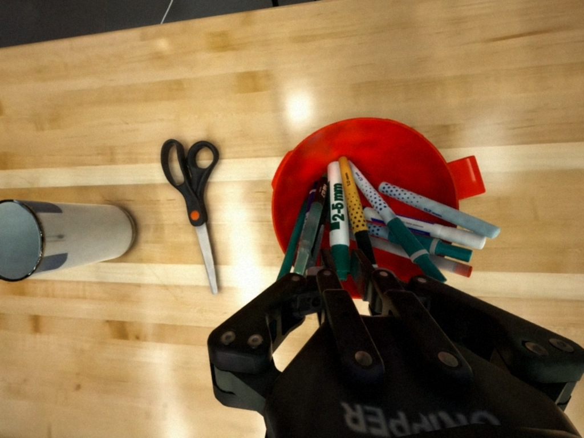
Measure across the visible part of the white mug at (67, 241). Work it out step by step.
Real size ≈ 6.8 cm
Endpoints: (67, 203), (67, 269)
Apparent size = 269 − 203 = 66 px
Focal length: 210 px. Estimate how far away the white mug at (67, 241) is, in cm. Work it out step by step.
Depth = focal length × real size ÷ apparent size = 210 × 6.8 ÷ 66 = 21.6 cm
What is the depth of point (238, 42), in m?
0.253
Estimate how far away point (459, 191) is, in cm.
15.7
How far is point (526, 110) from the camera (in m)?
0.213
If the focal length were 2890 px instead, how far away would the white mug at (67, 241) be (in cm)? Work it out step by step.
Depth = focal length × real size ÷ apparent size = 2890 × 6.8 ÷ 66 = 297.8 cm
